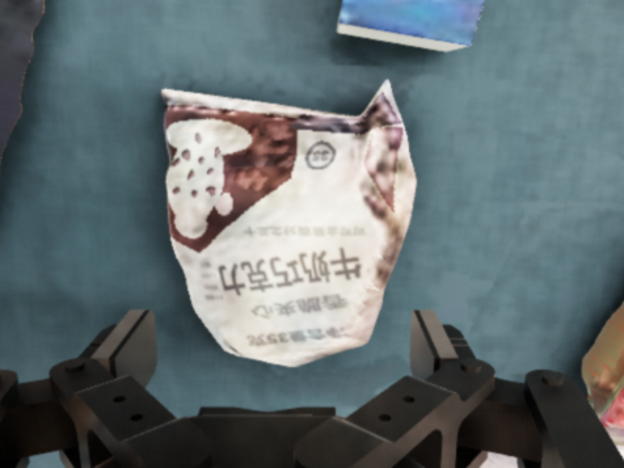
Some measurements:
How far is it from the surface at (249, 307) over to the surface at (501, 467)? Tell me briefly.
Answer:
Somewhere around 13.6 centimetres.
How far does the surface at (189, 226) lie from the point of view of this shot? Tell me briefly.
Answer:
21.7 centimetres from the camera.
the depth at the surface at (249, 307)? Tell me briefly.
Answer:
Somewhere near 22.4 centimetres.
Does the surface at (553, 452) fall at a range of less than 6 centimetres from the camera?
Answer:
Nope.
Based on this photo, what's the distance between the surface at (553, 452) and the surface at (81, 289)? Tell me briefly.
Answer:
Around 21.2 centimetres.
